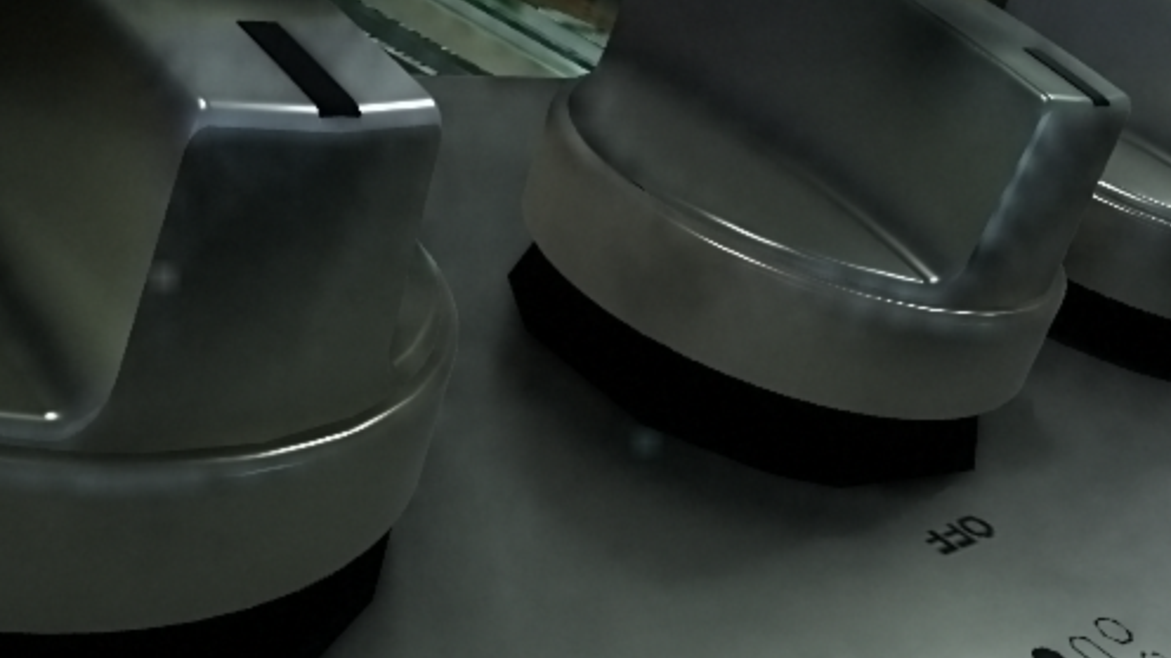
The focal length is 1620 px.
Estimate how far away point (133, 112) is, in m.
0.079
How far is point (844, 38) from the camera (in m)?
0.144
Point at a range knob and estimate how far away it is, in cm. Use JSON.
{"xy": [829, 79], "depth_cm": 14.5}
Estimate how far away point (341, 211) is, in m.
0.084
